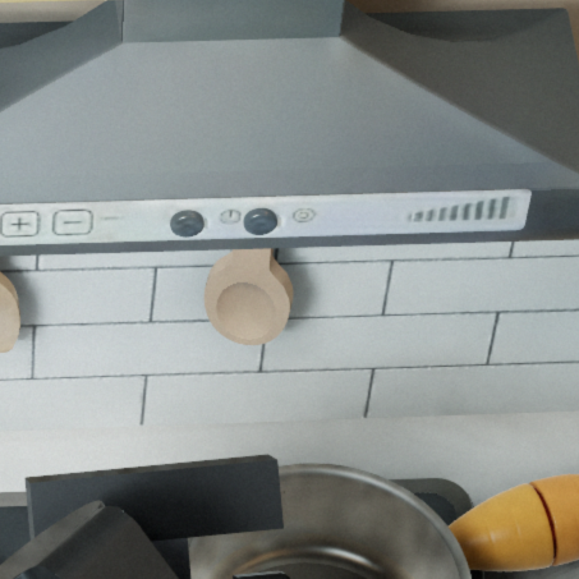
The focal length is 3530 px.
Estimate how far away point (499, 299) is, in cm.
149.6
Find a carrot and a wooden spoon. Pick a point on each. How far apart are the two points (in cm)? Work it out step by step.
Carrot: at (487, 533), depth ≈ 148.3 cm
Wooden spoon: at (242, 276), depth ≈ 144.1 cm
Gap across the image ≈ 15.2 cm
Depth gap = 148.3 - 144.1 = 4.2 cm
Total distance = √(gap across the image² + depth gap²) = √(15.2² + 4.2²) = 15.8 cm
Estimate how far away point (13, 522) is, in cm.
151.9
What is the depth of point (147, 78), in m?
1.264
